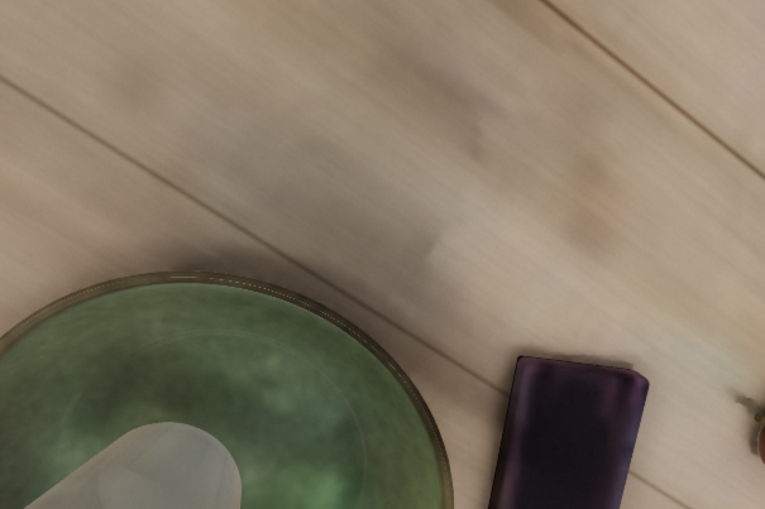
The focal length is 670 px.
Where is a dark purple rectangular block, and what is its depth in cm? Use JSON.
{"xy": [569, 462], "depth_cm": 32.1}
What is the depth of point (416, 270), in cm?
31.2
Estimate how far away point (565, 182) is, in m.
0.309
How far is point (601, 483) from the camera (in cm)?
32.5
